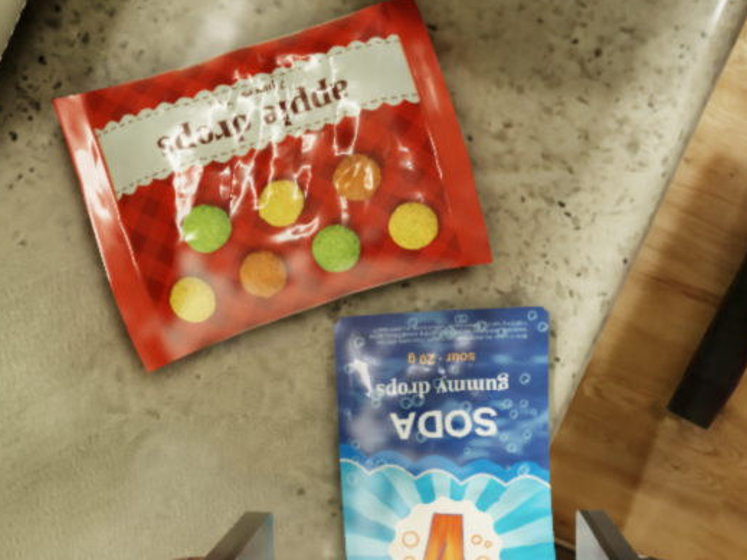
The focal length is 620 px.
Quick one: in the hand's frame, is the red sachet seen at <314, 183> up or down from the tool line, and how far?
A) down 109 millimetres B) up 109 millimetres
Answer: B) up 109 millimetres
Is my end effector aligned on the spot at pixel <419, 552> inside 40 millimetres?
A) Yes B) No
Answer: A) Yes
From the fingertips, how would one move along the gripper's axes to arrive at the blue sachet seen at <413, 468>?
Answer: left 6 millimetres; up 6 millimetres; forward 45 millimetres
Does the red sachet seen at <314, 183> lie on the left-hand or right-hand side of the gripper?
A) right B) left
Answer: B) left
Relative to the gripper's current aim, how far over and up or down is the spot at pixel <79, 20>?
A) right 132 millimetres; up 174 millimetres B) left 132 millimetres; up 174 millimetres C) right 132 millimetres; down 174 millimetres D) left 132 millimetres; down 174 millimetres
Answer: B) left 132 millimetres; up 174 millimetres
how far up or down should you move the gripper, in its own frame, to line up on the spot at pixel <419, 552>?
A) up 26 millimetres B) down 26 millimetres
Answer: B) down 26 millimetres
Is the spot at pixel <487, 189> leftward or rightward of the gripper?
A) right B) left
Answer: A) right
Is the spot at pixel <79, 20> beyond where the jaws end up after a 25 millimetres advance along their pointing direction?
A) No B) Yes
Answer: B) Yes
